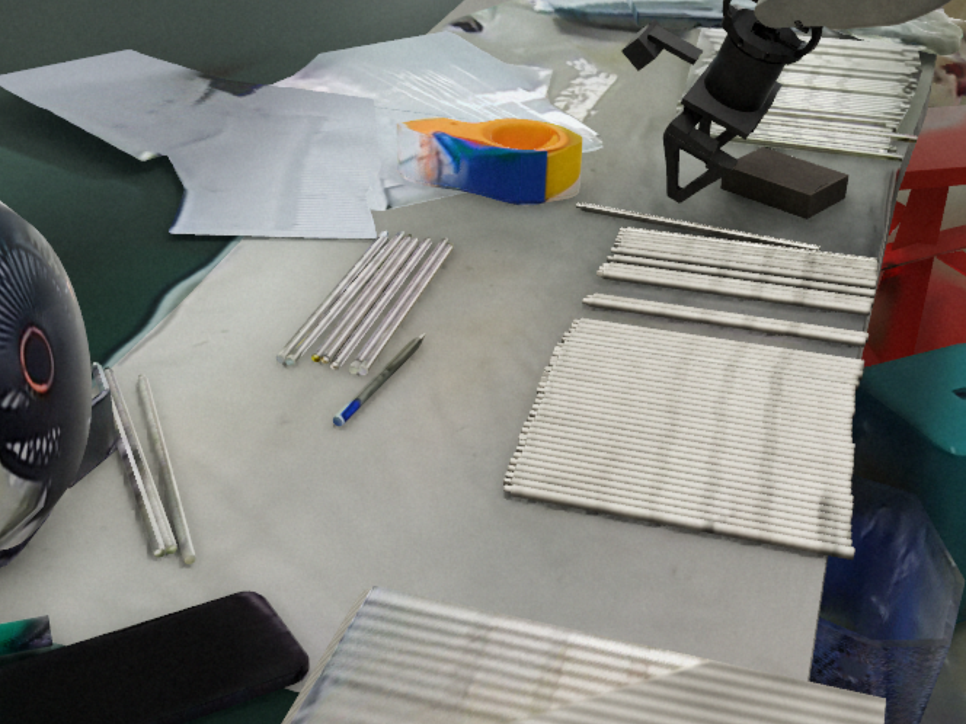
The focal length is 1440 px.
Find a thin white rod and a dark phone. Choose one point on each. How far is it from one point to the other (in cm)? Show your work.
Thin white rod: at (610, 492), depth ≈ 95.5 cm
Dark phone: at (152, 675), depth ≈ 79.6 cm
Offset across the image ≈ 28.3 cm
Depth offset = 95.5 - 79.6 = 15.9 cm
Total distance = √(offset across the image² + depth offset²) = √(28.3² + 15.9²) = 32.5 cm
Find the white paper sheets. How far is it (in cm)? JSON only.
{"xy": [246, 181], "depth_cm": 139.0}
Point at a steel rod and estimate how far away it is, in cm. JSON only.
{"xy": [656, 220], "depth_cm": 132.9}
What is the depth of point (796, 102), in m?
1.58
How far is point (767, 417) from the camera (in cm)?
103.6
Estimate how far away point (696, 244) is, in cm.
128.1
